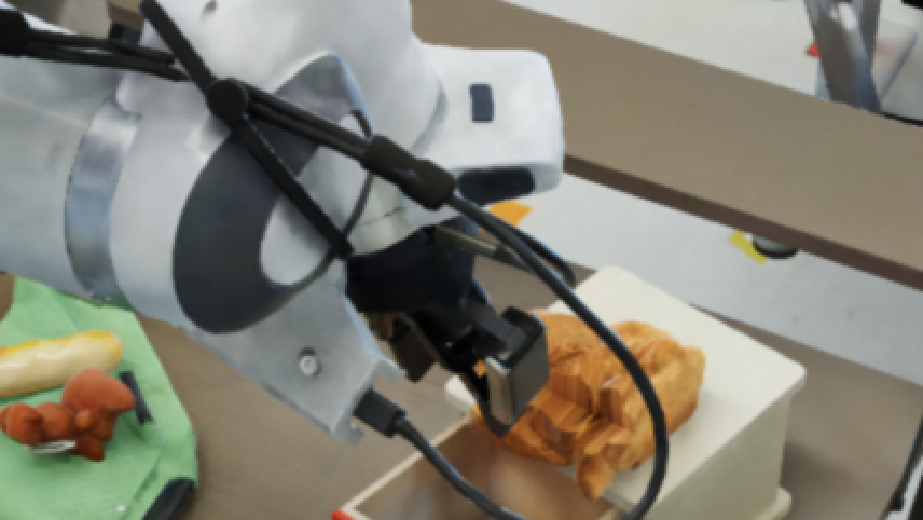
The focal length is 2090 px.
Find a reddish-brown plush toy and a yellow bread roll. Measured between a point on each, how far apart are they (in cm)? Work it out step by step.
Reddish-brown plush toy: at (83, 411), depth ≈ 123.2 cm
Yellow bread roll: at (24, 359), depth ≈ 129.0 cm
Offset in the image plane ≈ 5.7 cm
Depth offset = 129.0 - 123.2 = 5.8 cm
Total distance = sqrt(offset in the image plane^2 + depth offset^2) = sqrt(5.7^2 + 5.8^2) = 8.1 cm
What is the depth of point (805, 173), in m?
1.32
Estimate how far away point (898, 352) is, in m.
2.46
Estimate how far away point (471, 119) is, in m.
0.86
